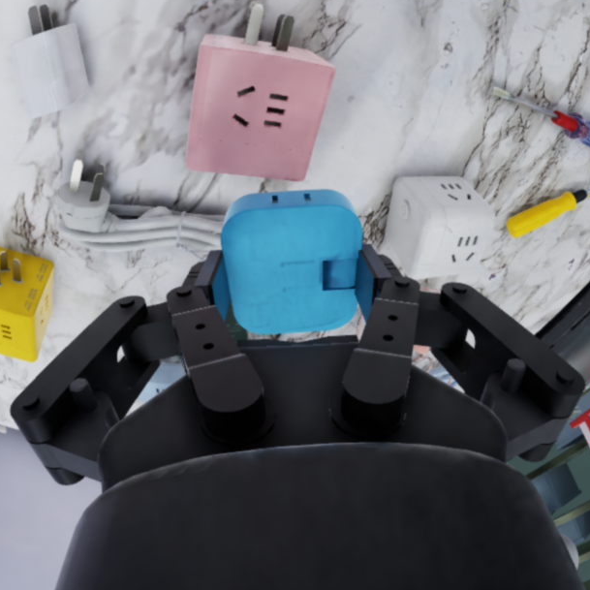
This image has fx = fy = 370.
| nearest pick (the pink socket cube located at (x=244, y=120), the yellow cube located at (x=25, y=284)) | the pink socket cube |
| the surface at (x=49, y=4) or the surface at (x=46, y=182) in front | the surface at (x=49, y=4) |
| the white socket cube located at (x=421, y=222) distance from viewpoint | 21.5 centimeters |
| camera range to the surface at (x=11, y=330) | 20.6 centimeters |
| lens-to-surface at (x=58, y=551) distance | 39.3 centimeters |
